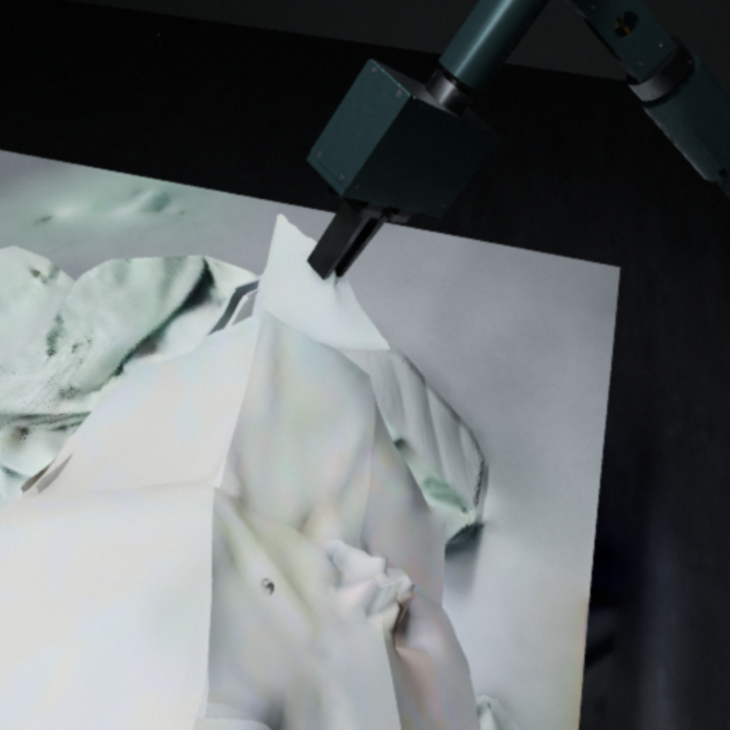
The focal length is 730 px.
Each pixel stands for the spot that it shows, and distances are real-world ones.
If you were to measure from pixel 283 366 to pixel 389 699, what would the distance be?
0.253 metres

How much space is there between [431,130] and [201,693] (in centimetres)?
39.1

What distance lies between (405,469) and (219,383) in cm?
19.5

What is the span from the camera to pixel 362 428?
610 mm

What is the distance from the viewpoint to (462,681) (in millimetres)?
568

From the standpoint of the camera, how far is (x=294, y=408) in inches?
22.40

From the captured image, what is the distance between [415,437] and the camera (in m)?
0.815

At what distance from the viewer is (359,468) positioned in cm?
59.4

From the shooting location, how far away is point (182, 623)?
0.389 meters

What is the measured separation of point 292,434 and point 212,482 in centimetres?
9.4

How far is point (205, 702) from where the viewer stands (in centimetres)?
35.9

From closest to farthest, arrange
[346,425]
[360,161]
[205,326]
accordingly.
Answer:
[360,161] → [346,425] → [205,326]

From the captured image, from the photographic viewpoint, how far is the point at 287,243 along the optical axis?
643mm

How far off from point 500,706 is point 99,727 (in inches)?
18.11

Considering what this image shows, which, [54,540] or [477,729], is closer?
[54,540]

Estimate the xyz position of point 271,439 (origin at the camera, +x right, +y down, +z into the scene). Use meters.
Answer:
(-0.070, 0.056, 0.542)

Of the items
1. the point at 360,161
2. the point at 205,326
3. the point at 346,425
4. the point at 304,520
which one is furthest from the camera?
the point at 205,326

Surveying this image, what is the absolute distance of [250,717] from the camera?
370 mm

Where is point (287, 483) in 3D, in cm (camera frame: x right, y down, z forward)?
(-5.8, 8.8, 53.6)

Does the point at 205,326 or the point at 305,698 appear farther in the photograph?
the point at 205,326

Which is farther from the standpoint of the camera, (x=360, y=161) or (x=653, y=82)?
(x=653, y=82)

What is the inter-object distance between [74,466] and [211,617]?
0.613ft

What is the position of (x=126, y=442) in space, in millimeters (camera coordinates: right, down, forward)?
(-177, 58, 538)
